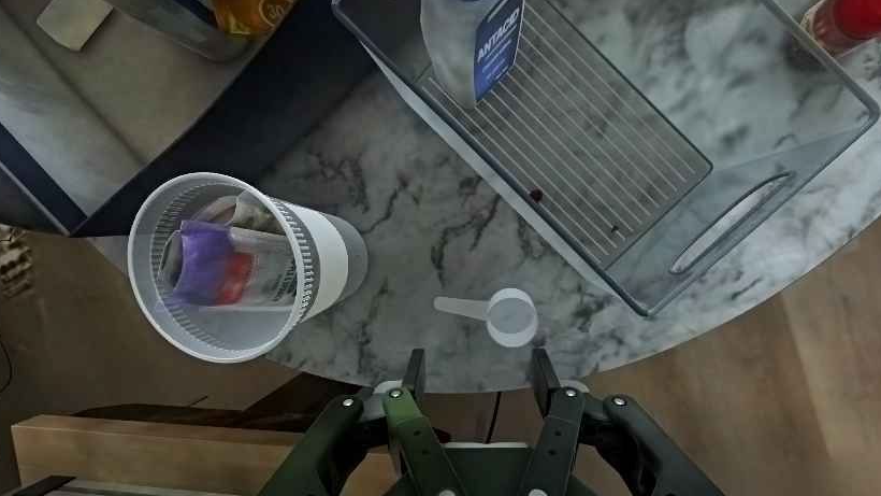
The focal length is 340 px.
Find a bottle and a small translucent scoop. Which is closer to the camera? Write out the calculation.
Bottle: pixel (457, 32), depth ≈ 19.9 cm
Small translucent scoop: pixel (520, 323), depth ≈ 28.1 cm
Depths: 19.9 < 28.1
Closer: bottle
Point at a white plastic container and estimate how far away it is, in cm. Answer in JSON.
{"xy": [321, 250], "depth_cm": 23.6}
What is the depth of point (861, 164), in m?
0.280
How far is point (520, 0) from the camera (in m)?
0.205
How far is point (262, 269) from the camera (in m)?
0.248
